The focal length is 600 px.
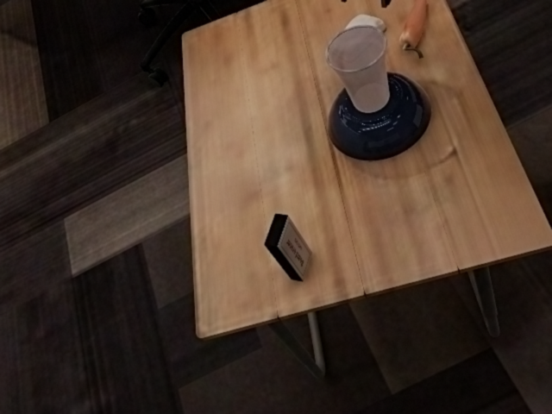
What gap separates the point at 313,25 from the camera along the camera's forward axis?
4.378ft

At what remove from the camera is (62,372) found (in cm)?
171.5

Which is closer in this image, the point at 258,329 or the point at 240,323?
the point at 240,323

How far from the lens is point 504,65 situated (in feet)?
5.699

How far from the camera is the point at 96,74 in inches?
93.93

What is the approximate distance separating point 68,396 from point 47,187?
80.1cm

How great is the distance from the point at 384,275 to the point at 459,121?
0.324 metres

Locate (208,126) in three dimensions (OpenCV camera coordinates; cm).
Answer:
(-14.6, -17.3, 128.5)

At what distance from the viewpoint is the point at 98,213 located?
1.988 meters

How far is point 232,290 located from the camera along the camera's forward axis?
105.6 centimetres

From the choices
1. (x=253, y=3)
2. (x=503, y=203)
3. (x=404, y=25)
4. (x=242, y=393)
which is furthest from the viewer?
(x=253, y=3)

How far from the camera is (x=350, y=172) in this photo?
1.099 metres

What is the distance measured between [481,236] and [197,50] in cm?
82.0

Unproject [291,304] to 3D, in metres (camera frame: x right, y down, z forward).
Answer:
(0.025, 0.164, 1.002)

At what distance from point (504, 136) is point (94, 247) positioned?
4.413 ft

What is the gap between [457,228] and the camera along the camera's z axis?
3.186 ft

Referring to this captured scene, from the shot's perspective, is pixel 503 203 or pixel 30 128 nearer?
pixel 503 203
